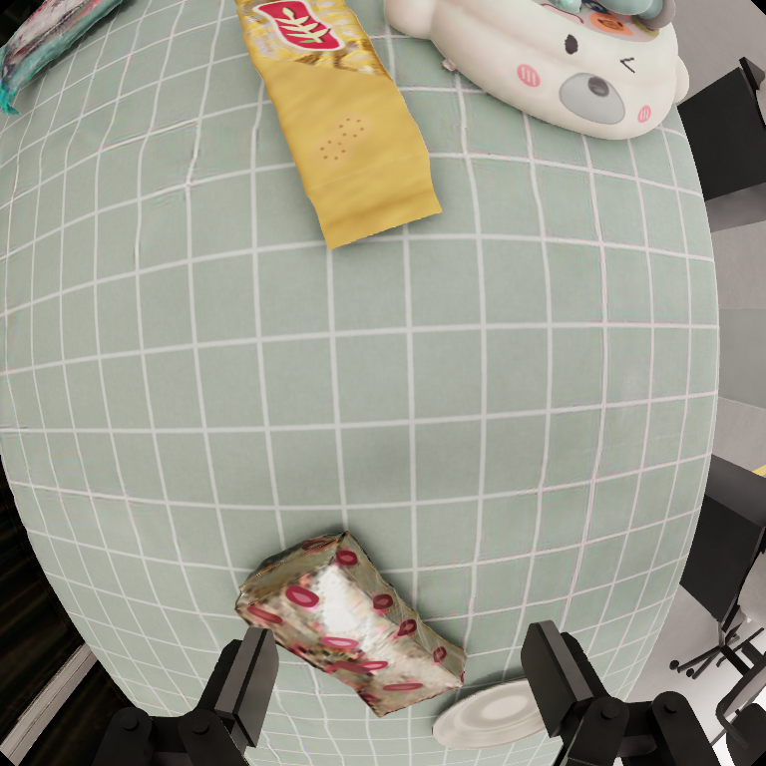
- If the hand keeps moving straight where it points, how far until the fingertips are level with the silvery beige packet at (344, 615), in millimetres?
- about 63 mm
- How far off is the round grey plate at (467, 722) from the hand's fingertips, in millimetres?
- about 277 mm
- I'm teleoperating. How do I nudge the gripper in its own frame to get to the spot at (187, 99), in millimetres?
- left by 130 mm / up by 255 mm / forward by 92 mm
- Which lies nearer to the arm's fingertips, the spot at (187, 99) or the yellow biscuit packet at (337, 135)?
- the yellow biscuit packet at (337, 135)
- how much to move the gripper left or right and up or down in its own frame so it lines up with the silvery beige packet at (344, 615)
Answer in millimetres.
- left by 28 mm / down by 51 mm
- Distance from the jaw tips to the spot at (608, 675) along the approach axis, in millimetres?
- about 98 mm
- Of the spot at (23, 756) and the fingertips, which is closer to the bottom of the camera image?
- the spot at (23, 756)
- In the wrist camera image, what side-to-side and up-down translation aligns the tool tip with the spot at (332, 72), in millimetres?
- left by 29 mm / up by 223 mm
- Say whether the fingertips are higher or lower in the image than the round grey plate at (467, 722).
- higher
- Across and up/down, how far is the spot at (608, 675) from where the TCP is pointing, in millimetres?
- right by 220 mm / down by 222 mm
